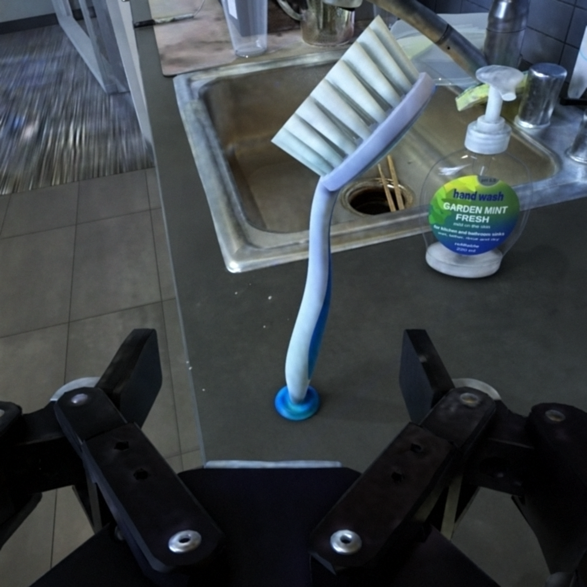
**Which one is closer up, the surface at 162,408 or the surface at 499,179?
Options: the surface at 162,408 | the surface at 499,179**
the surface at 499,179

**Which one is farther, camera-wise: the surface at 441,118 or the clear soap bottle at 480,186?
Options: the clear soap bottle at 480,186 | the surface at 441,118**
the surface at 441,118

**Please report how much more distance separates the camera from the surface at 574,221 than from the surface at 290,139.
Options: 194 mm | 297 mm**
297 mm

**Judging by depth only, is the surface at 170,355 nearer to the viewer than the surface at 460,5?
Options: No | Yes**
No

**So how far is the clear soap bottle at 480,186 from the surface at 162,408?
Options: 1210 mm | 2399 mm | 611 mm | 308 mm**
1210 mm

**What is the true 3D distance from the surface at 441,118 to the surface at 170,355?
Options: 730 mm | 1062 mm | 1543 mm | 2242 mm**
1062 mm

